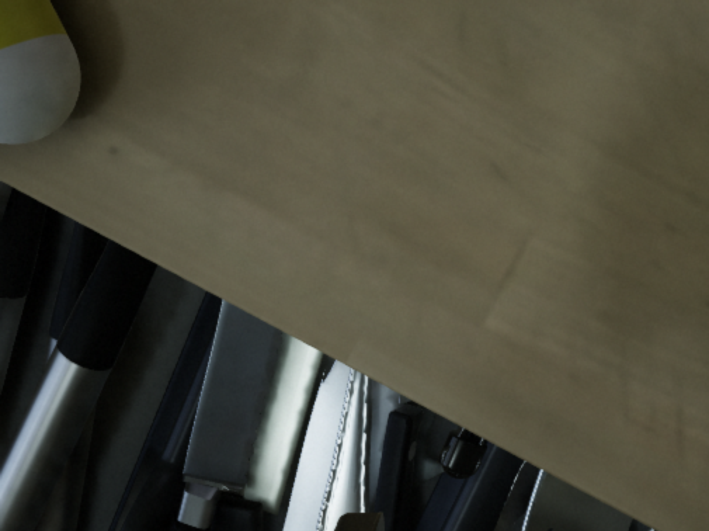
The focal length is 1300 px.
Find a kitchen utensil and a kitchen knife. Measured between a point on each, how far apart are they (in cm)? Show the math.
Kitchen utensil: pixel (32, 478), depth ≈ 45.4 cm
Kitchen knife: pixel (237, 378), depth ≈ 46.6 cm
Difference across the image ≈ 7.7 cm
Depth difference = 46.6 - 45.4 = 1.2 cm
Distance = √(difference across the image² + depth difference²) = √(7.7² + 1.2²) = 7.8 cm
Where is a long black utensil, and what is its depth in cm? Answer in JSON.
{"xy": [395, 486], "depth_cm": 46.3}
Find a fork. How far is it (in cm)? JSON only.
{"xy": [563, 521], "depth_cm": 46.6}
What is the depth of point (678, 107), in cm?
26.7
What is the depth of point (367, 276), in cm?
28.1
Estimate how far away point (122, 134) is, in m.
0.278
